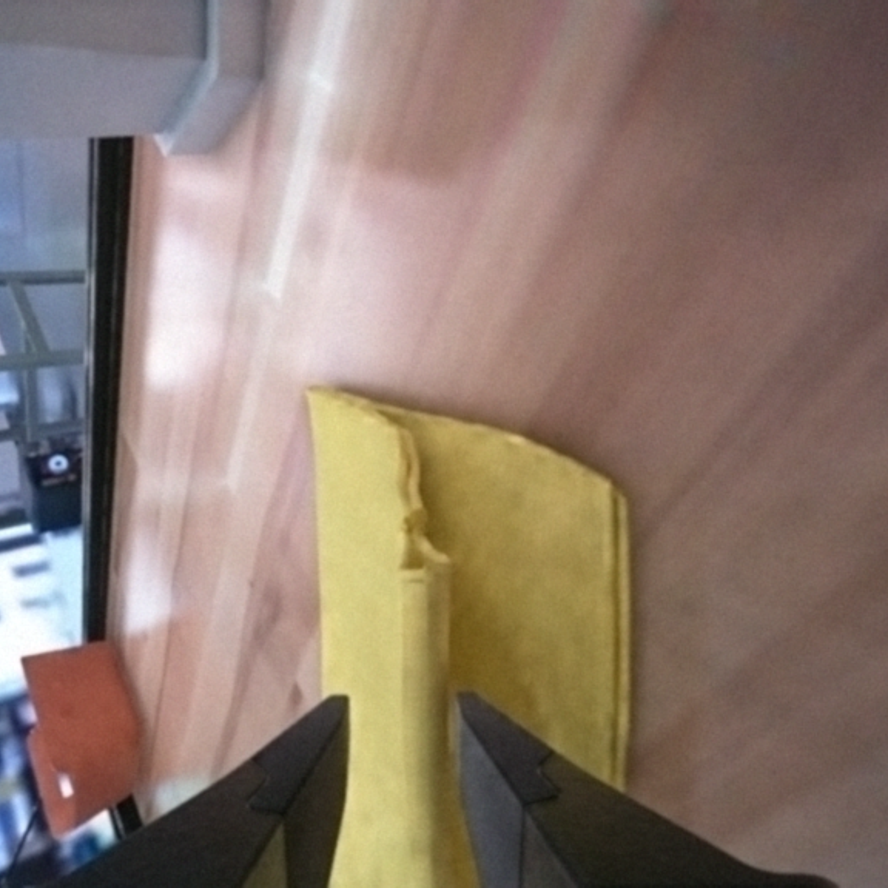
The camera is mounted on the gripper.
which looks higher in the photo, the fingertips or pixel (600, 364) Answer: In the photo, pixel (600, 364) appears higher than the fingertips.
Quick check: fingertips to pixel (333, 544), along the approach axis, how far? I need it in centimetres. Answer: Approx. 11.9 centimetres.
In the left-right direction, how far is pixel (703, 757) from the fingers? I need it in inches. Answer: For pixel (703, 757): 2.7 inches right.
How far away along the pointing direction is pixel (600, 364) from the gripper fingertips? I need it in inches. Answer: Close to 1.5 inches.
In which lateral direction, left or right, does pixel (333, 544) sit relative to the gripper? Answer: My answer: left.
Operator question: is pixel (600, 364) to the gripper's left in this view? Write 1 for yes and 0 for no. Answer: 0
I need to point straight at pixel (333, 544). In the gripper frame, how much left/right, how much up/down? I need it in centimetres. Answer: Move 2.4 centimetres left and 1.3 centimetres down.
